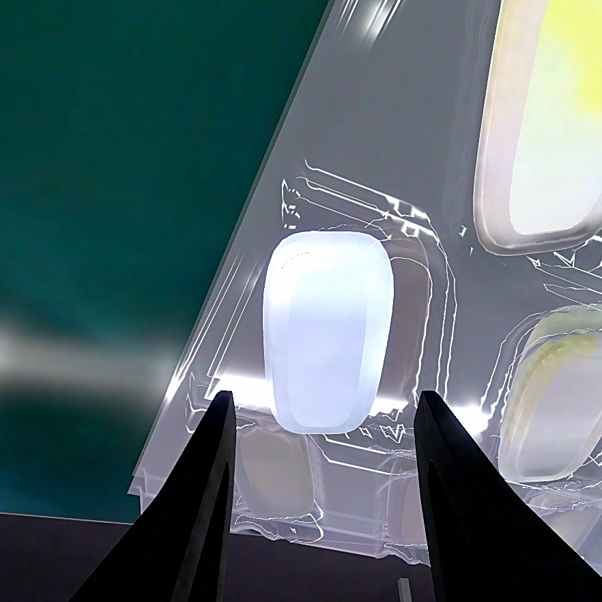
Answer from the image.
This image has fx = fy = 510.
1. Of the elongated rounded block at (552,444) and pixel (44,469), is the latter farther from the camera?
yep
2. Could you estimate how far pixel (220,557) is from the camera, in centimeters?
It's 10.5 centimeters away.
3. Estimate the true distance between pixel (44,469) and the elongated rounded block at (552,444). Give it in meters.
~0.184 meters
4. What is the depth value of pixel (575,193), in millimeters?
It's 95 millimeters away.
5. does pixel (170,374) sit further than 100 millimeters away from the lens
yep
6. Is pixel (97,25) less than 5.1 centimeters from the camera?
nope
